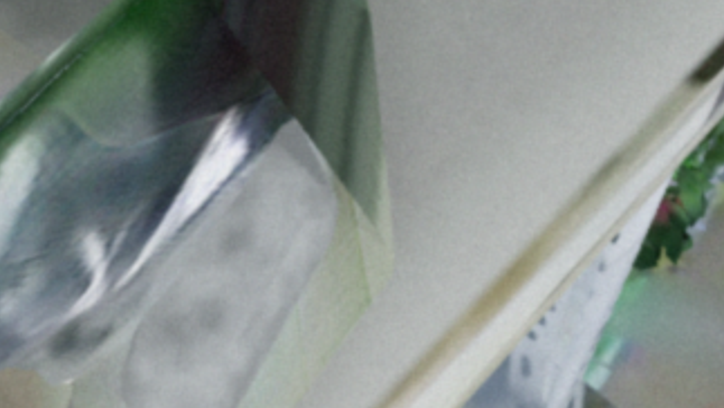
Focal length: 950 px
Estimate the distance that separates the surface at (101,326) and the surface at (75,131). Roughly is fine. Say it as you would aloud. four centimetres
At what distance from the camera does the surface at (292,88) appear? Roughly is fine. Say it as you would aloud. twelve centimetres
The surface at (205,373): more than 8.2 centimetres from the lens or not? yes
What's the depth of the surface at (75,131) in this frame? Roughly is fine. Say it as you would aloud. nine centimetres
